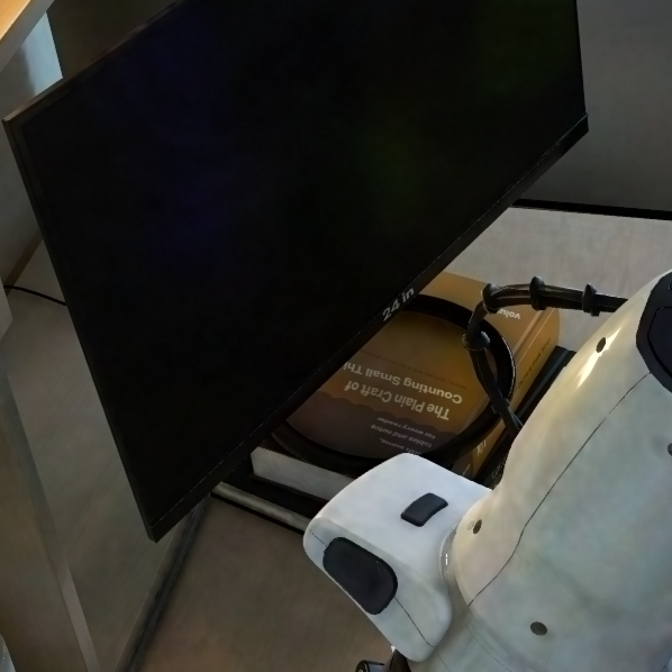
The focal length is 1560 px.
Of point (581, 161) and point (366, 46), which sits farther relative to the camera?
point (581, 161)

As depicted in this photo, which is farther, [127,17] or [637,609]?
[127,17]

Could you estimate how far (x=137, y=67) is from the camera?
34.95 inches

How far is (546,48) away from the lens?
1227 millimetres

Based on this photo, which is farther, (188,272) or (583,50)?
(583,50)

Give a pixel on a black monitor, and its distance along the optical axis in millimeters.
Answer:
[247,194], 996 millimeters

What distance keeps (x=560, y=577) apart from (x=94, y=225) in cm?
46.9

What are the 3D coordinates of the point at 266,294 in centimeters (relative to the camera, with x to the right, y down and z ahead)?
(-4.6, -2.7, 104.1)

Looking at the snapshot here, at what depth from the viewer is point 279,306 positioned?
1055 mm

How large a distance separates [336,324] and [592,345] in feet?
2.04

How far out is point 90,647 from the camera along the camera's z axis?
1.10 meters

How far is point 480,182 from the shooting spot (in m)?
1.21

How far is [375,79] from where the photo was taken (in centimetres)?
106.5

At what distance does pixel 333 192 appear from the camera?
1065 mm

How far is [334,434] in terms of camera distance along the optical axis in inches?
47.37

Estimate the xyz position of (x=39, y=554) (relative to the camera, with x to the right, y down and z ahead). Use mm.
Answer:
(-193, 142, 1017)

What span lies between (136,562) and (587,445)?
0.76 metres

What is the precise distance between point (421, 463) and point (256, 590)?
60.3 cm
